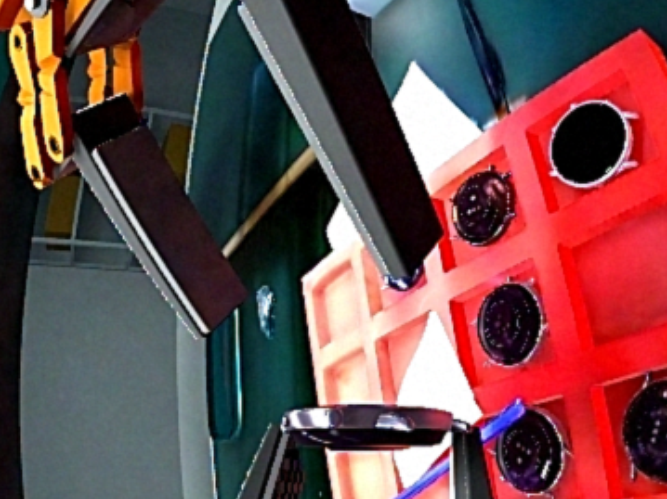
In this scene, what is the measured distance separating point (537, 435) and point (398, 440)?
0.136m

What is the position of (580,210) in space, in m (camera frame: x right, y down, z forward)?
(0.110, -0.021, 0.214)

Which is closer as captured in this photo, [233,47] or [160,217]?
[160,217]

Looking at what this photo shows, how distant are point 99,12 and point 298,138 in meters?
0.371

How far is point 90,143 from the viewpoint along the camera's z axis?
13.5 centimetres

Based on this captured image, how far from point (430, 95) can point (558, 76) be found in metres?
0.120

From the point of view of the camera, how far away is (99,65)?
15.2 cm

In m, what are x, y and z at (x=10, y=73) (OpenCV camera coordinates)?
(-0.240, -0.140, 0.320)

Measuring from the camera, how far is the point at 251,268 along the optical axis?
0.686 m

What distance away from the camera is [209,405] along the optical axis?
0.782 meters

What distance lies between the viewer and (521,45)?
0.977ft

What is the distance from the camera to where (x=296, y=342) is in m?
0.527

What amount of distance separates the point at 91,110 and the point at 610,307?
213 mm

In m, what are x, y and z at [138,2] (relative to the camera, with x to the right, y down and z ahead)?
(-0.051, -0.064, 0.117)

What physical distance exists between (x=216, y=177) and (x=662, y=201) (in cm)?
64.6

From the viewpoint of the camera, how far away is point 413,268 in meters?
0.102

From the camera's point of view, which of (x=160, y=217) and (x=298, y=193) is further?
(x=298, y=193)

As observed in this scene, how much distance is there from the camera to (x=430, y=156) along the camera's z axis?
1.180ft

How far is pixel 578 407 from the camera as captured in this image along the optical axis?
195 millimetres

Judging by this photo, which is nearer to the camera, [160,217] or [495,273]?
[160,217]

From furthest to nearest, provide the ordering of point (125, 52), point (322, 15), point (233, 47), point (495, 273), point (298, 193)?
point (233, 47) > point (298, 193) > point (495, 273) > point (125, 52) > point (322, 15)

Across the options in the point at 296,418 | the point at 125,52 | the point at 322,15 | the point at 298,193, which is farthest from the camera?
the point at 298,193

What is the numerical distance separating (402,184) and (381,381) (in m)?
0.246
